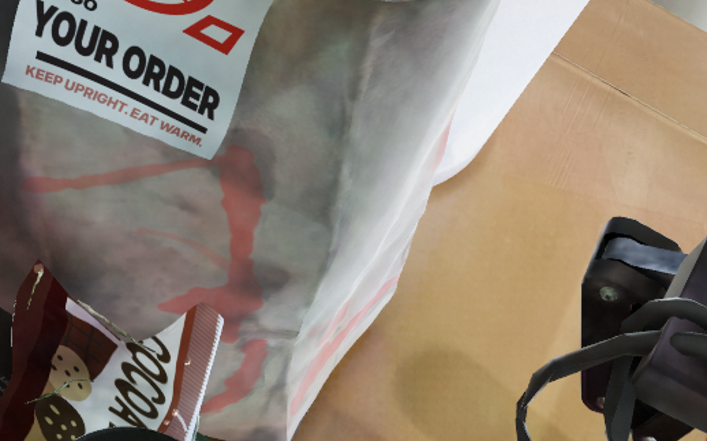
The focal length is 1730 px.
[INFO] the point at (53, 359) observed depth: 55.7 centimetres
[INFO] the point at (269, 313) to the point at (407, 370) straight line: 14.5 centimetres
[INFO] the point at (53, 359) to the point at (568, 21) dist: 28.2 centimetres
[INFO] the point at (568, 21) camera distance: 72.7 centimetres
